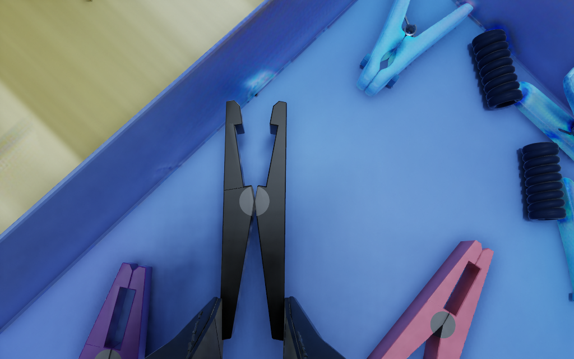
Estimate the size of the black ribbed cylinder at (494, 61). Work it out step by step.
True span ≈ 3.0 cm
Edge pixels: (486, 31), (507, 106)
Apparent span = √((507 − 486)² + (106 − 31)²) = 78 px
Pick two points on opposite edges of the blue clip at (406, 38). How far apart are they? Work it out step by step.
True span ≈ 2.0 cm
Edge pixels: (387, 17), (421, 54)
Apparent span = √((421 − 387)² + (54 − 17)²) = 50 px
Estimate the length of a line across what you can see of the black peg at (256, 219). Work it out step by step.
True span ≈ 1.9 cm
Edge pixels: (222, 219), (285, 220)
Apparent span = √((285 − 222)² + (220 − 219)²) = 63 px
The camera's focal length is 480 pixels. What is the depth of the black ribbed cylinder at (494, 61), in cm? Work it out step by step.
Distance = focal length × true span ÷ apparent span = 480 × 3.0 ÷ 78 = 18.5 cm
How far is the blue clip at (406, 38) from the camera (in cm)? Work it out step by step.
Distance = focal length × true span ÷ apparent span = 480 × 2.0 ÷ 50 = 19.2 cm
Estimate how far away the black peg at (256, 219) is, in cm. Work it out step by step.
Distance = focal length × true span ÷ apparent span = 480 × 1.9 ÷ 63 = 14.5 cm
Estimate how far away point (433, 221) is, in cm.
18.5
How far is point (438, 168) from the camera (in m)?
0.188
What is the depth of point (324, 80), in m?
0.190
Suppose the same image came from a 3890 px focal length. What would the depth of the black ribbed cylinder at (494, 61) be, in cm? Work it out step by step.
Distance = focal length × true span ÷ apparent span = 3890 × 3.0 ÷ 78 = 149.6 cm
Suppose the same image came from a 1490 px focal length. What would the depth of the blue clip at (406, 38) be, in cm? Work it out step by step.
Distance = focal length × true span ÷ apparent span = 1490 × 2.0 ÷ 50 = 59.6 cm
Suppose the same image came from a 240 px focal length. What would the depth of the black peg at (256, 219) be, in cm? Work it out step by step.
Distance = focal length × true span ÷ apparent span = 240 × 1.9 ÷ 63 = 7.2 cm
